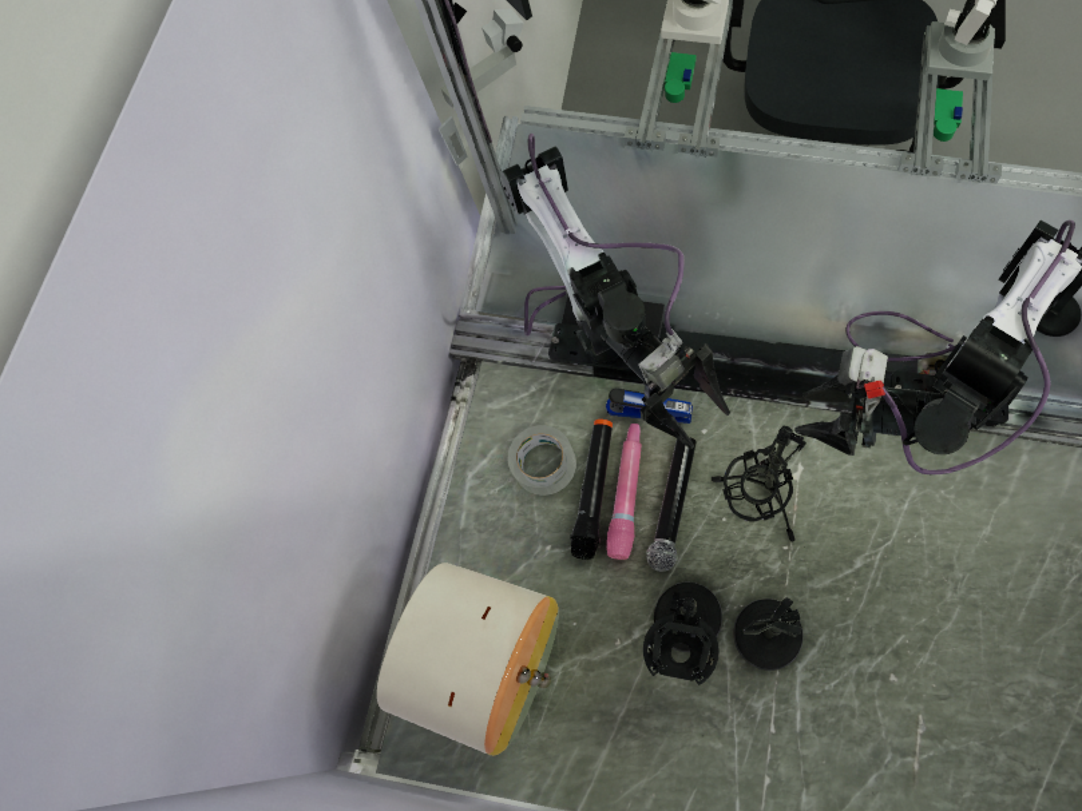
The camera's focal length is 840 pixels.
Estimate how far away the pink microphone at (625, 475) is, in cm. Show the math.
Physical span ≈ 23.8 cm
Edges: (618, 559), (630, 425)
Apparent span = √((630 − 618)² + (559 − 425)²) = 135 px
Distance = focal length × physical span ÷ apparent span = 840 × 23.8 ÷ 135 = 148.1 cm
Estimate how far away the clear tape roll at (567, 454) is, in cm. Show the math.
Physical span ≈ 12.0 cm
Edges: (526, 429), (557, 491)
Apparent span = √((557 − 526)² + (491 − 429)²) = 69 px
Distance = focal length × physical span ÷ apparent span = 840 × 12.0 ÷ 69 = 146.1 cm
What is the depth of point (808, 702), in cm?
132.6
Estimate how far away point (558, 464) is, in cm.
148.2
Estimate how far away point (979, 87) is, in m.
1.713
